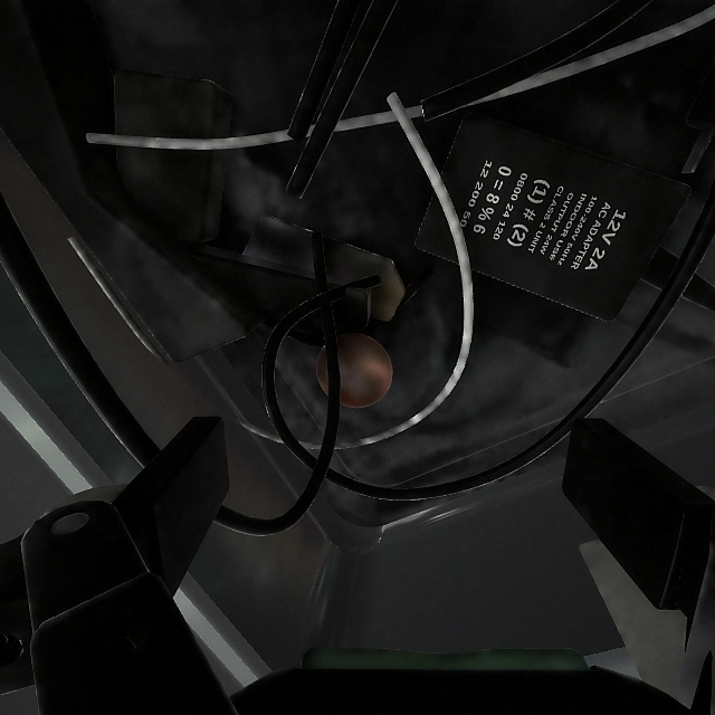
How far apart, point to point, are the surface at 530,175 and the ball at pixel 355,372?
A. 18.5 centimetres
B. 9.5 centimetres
B.

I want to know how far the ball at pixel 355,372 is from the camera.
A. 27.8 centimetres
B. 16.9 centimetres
B.

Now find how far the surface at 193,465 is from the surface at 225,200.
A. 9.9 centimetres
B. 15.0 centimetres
B.

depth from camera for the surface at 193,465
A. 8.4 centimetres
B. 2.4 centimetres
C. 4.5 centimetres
A.

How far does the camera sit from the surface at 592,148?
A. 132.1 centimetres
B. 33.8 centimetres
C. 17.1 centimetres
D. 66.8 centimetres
C.

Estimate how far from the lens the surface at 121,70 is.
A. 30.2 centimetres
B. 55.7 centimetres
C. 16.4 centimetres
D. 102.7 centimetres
C.

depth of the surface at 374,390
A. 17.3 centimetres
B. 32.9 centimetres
A.

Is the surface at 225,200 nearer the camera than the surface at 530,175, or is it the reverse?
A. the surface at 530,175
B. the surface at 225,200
A.

